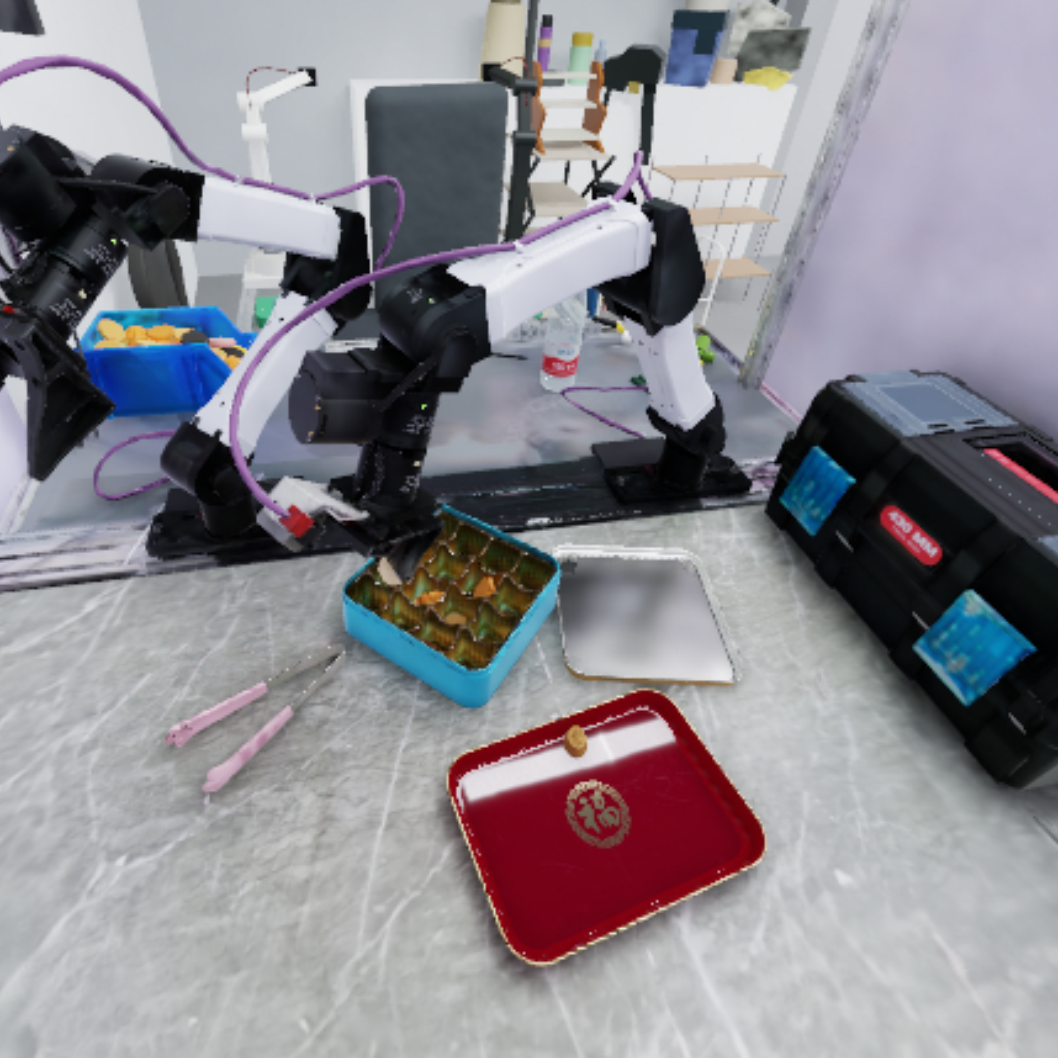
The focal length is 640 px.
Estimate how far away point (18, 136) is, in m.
0.456
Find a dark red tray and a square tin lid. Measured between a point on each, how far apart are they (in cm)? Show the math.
Dark red tray: pixel (630, 824), depth ~ 55.2 cm
Square tin lid: pixel (622, 605), depth ~ 74.2 cm
Offset in the image plane ~ 15.6 cm
Depth offset = 74.2 - 55.2 = 19.0 cm
Distance = sqrt(offset in the image plane**2 + depth offset**2) = sqrt(15.6**2 + 19.0**2) = 24.6 cm
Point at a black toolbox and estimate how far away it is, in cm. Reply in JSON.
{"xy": [1017, 595], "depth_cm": 55.1}
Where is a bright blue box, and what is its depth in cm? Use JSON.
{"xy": [413, 652], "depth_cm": 64.0}
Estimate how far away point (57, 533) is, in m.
0.813
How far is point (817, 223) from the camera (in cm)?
95.7
